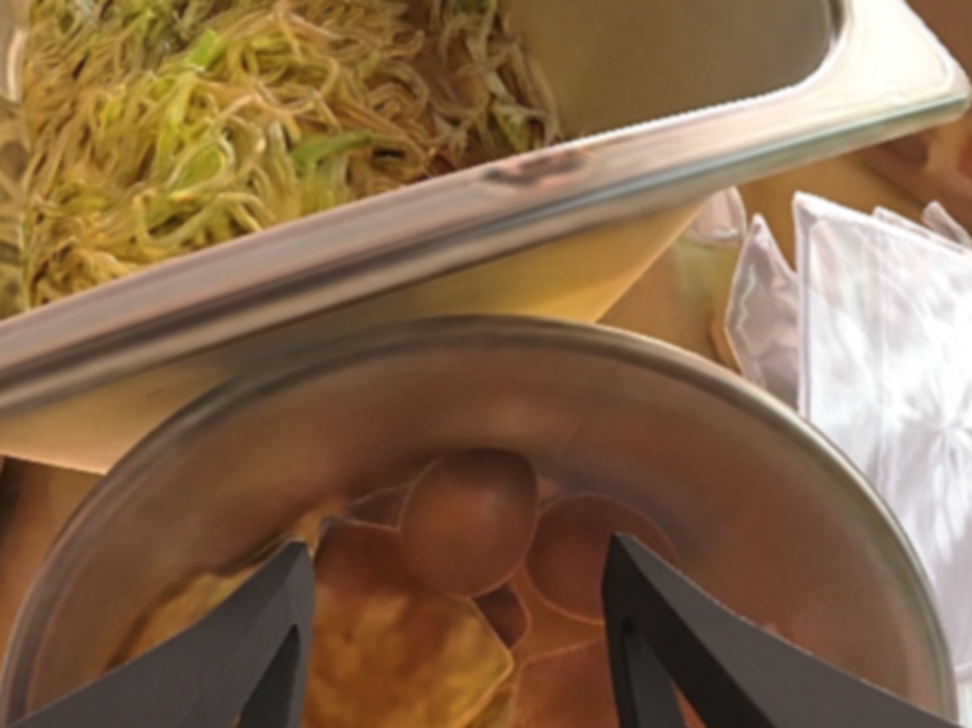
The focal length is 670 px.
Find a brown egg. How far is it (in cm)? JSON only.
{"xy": [480, 529], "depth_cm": 16.4}
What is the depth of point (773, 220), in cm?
26.4
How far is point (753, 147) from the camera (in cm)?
8.9
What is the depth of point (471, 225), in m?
0.081
